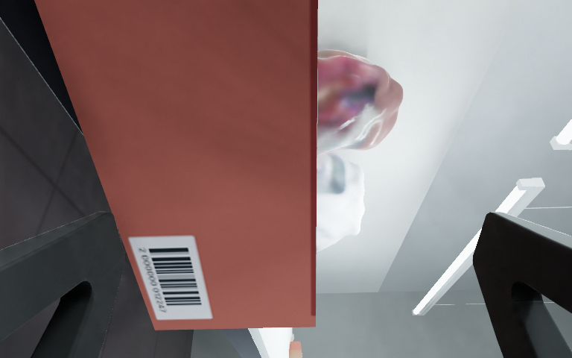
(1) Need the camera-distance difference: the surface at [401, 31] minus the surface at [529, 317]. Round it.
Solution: around 41 inches
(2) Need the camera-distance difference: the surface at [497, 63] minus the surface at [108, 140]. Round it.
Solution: around 44 inches
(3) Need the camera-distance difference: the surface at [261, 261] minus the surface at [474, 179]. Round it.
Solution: around -64 inches
